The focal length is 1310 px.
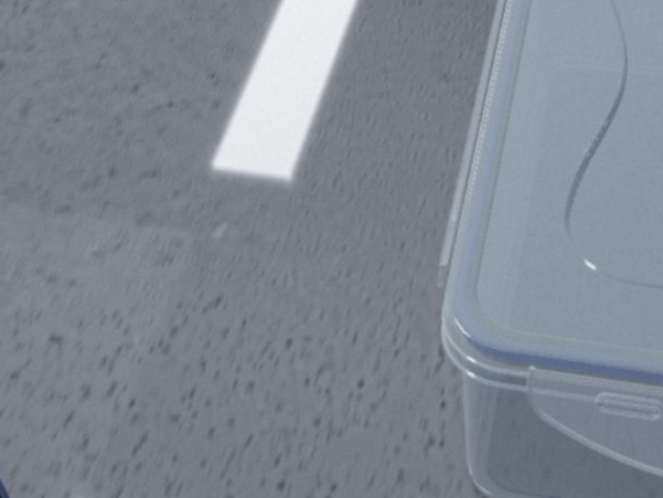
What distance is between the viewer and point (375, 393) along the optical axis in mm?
377

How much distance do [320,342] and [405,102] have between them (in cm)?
11.1

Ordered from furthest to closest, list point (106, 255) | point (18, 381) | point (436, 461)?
point (106, 255), point (18, 381), point (436, 461)

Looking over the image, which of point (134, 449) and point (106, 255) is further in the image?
point (106, 255)

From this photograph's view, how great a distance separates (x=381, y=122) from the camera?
0.46 metres

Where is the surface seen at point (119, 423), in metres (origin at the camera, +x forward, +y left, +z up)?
(0.374, 0.060, -0.050)

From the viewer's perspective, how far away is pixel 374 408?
14.72 inches

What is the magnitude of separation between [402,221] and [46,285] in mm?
114

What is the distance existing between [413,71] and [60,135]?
5.01 inches

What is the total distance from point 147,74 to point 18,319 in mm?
118

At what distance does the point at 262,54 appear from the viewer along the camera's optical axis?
48.3 cm

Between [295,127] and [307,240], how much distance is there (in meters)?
0.05

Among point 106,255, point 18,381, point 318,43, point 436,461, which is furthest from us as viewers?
point 318,43

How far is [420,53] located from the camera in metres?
0.48

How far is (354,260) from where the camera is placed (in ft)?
1.35

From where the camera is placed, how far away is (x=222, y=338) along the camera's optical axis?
0.39 metres

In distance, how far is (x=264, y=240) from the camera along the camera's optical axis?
0.42 meters

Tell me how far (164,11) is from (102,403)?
18.4 cm

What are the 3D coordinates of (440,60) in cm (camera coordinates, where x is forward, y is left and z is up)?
(47.7, -4.0, 6.8)

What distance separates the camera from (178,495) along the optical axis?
35.7 centimetres

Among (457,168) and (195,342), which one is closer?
(195,342)

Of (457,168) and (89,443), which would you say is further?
(457,168)

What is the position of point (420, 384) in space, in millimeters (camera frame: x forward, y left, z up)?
(379, -26, -39)
